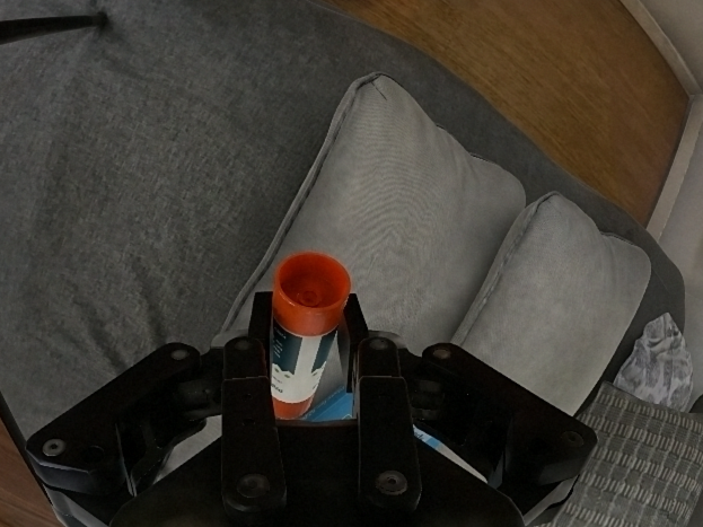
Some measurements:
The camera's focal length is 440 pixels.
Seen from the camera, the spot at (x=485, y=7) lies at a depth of 1163 mm.
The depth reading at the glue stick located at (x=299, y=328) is 153 mm.
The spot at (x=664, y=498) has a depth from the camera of 767 mm.
